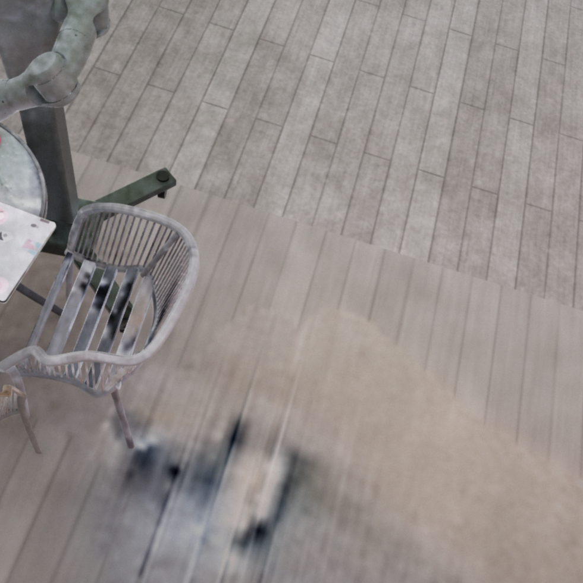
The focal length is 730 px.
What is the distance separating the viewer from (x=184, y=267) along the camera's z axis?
91.14 inches

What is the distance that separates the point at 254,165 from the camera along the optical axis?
137.97 inches

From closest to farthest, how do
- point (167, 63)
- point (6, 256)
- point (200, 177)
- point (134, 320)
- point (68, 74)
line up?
point (68, 74)
point (6, 256)
point (134, 320)
point (200, 177)
point (167, 63)

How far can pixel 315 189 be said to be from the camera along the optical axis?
11.449 feet

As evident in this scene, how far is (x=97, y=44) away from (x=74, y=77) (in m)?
1.99

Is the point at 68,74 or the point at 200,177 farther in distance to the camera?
the point at 200,177

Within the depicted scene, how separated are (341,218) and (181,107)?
38.02 inches

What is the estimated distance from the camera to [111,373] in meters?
2.37

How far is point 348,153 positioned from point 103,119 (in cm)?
118.5

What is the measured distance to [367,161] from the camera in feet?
11.94

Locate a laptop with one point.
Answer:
(6, 232)

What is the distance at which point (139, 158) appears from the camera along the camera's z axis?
134.15 inches

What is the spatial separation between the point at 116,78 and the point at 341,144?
1154 millimetres

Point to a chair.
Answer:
(75,361)

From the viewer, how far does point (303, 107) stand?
3756 millimetres

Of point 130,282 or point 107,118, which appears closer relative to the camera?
point 130,282

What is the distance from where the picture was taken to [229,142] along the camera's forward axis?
11.652 ft

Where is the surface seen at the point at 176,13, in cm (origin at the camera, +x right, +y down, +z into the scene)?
(-61.1, -147.4, 395.8)

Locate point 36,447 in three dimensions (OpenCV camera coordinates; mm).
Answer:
(-900, 549, 2553)
